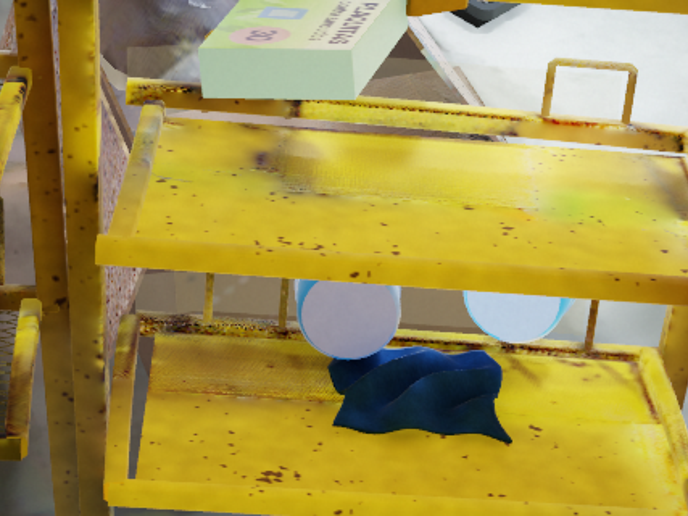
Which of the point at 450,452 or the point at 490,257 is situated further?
the point at 450,452

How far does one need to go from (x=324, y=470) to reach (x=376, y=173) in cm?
15.3

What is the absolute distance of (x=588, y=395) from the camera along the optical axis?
115.8cm

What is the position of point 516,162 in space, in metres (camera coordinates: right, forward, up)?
(0.087, 1.072, 0.048)

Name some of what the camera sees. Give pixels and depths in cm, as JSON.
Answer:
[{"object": "blue cloth", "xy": [439, 382], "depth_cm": 112.9}]

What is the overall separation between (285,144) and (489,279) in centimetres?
17.1

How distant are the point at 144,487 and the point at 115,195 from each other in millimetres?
266

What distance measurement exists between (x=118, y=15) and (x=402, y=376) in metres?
0.35

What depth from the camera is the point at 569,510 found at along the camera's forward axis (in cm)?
104.4

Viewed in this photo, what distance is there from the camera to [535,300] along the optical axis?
1125 millimetres

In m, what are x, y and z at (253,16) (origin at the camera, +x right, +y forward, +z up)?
(-0.041, 0.959, 0.109)

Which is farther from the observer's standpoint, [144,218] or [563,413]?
[563,413]

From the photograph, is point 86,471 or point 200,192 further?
point 86,471

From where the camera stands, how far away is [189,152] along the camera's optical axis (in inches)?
41.16

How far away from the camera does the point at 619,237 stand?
1.00 metres

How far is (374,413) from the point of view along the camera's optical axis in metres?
1.11

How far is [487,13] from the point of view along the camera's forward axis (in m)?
1.70

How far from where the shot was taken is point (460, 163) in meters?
1.06
